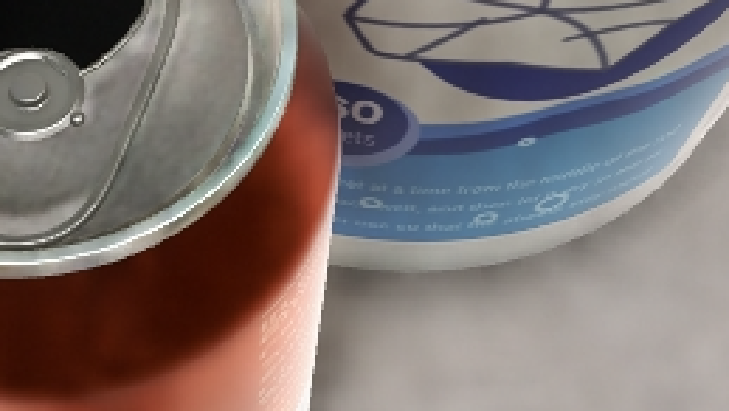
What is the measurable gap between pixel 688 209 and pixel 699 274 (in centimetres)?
1.5

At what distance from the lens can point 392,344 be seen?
0.797ft

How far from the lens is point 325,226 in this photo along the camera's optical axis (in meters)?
0.141

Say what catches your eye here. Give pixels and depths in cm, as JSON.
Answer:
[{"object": "red soda can", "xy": [85, 111], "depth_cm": 12.6}]

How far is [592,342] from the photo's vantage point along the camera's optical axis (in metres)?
0.247

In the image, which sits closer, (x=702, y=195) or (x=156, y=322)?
(x=156, y=322)

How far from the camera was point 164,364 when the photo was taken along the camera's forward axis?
12.7cm

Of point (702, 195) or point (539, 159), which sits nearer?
point (539, 159)

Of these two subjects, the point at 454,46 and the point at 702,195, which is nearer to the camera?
the point at 454,46

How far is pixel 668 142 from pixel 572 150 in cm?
2.8

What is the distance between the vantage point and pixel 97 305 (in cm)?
12.0

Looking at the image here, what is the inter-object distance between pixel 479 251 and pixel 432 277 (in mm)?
12

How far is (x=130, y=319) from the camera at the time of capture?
0.122 metres

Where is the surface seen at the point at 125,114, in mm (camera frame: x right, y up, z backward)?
(-24, 9, -127)

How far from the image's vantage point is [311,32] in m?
0.144

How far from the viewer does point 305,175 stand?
0.133m

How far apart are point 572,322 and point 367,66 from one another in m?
0.088

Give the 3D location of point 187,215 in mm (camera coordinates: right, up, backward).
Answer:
(-16, -1, -116)
